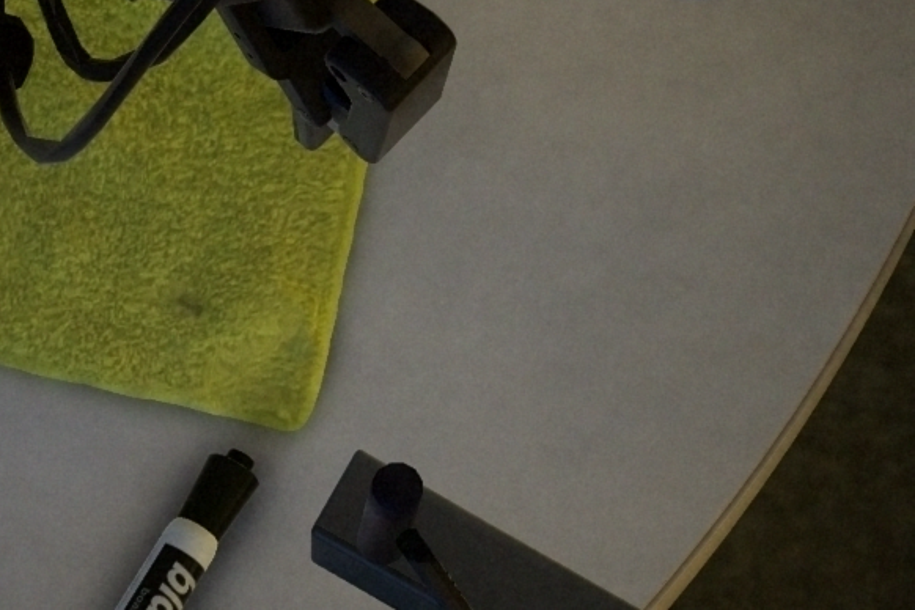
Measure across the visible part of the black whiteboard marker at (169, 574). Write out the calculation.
Physical span ≈ 1.7 cm
Edges: (146, 560), (193, 589)
Span in the image = sqrt((193 - 146)^2 + (589 - 560)^2) = 55 px
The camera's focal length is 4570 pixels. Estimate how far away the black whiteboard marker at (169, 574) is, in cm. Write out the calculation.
Distance = focal length * physical span / span in the image = 4570 * 1.7 / 55 = 141.3 cm
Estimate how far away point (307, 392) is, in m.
1.43
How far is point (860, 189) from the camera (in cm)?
146.2
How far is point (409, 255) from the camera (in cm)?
145.0
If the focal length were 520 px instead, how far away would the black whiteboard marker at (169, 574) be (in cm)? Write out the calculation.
Distance = focal length * physical span / span in the image = 520 * 1.7 / 55 = 16.1 cm
